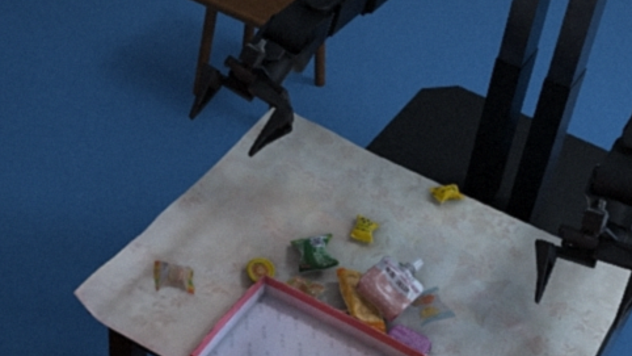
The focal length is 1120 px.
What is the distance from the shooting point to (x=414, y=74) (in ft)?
9.61

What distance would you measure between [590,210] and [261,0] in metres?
1.36

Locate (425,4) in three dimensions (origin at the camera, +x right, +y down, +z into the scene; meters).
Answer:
(0.311, -0.491, 3.179)

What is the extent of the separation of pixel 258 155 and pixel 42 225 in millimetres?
835

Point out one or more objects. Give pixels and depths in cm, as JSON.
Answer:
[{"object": "green pea packet", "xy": [311, 262], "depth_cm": 155.5}, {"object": "orange edged biscuit packet", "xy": [359, 310], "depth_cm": 149.6}]

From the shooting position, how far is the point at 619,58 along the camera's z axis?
3077 mm

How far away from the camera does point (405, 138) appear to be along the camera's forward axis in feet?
7.71

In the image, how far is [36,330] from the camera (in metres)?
2.19

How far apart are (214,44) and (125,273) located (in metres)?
1.49

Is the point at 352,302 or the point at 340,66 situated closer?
the point at 352,302

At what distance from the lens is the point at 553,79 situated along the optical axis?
1951 millimetres

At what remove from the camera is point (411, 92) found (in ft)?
9.41

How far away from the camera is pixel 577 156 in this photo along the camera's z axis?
2.36m

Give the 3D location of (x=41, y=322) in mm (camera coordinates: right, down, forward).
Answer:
(-535, 281, 2204)

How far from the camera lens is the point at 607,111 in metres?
2.90

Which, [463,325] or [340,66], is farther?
[340,66]

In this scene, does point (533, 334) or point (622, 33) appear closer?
point (533, 334)

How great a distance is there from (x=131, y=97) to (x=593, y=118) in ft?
3.82
